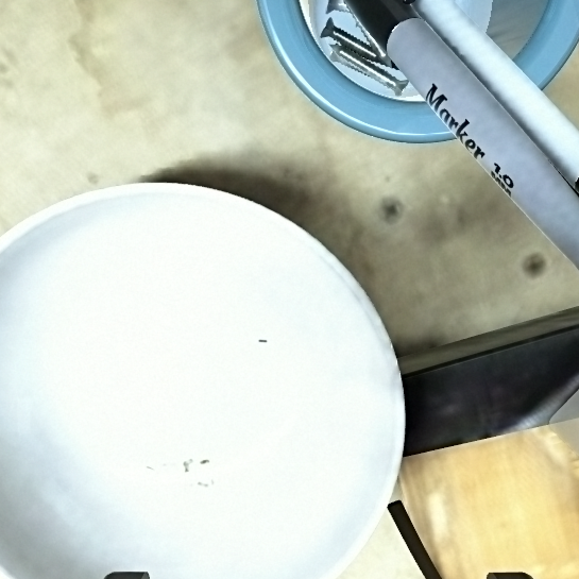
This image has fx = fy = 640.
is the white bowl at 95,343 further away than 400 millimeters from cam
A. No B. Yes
A
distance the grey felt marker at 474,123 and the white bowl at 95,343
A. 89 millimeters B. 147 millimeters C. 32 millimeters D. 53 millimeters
B
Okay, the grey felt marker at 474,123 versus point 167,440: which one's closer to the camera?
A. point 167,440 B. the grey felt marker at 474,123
B
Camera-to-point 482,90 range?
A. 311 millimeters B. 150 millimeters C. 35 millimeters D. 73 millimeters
B
